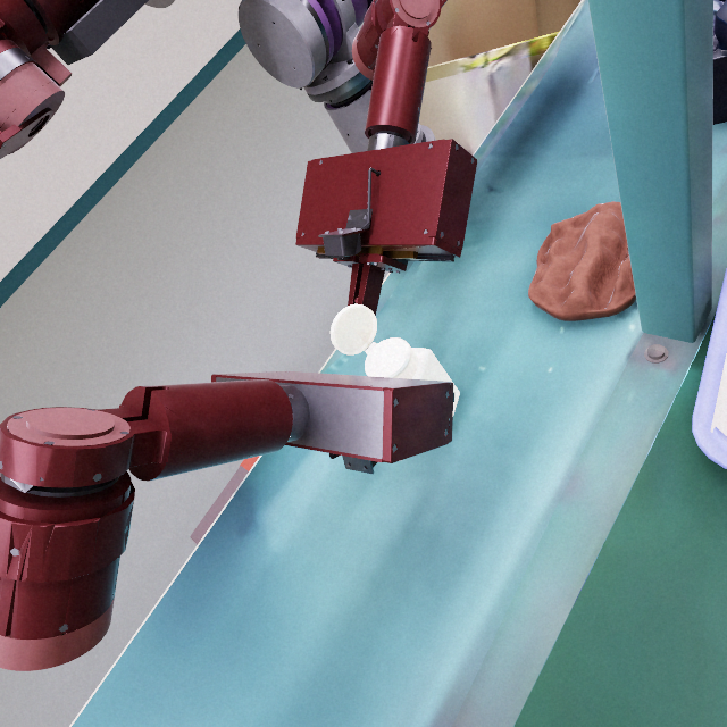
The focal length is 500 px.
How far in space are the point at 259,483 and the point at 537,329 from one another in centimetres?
33.9

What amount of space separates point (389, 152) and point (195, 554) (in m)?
0.455

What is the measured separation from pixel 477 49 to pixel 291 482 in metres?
1.256

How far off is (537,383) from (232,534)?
352 mm

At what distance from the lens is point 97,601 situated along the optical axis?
8.72 inches

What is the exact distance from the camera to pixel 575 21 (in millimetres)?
759

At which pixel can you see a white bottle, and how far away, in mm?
(393, 356), 434 mm

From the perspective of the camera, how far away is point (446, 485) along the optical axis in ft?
1.468

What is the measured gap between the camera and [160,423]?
237mm

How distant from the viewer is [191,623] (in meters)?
0.500

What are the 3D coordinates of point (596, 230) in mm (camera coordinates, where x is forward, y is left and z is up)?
(479, -224, 128)

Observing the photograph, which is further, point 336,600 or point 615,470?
point 336,600

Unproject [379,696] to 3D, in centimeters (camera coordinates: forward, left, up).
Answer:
(38.0, -1.3, -25.4)

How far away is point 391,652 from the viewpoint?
393mm

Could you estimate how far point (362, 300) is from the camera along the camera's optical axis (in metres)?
0.441

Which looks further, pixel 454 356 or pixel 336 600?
pixel 454 356

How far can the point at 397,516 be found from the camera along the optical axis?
17.90 inches

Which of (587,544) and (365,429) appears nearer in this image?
(365,429)
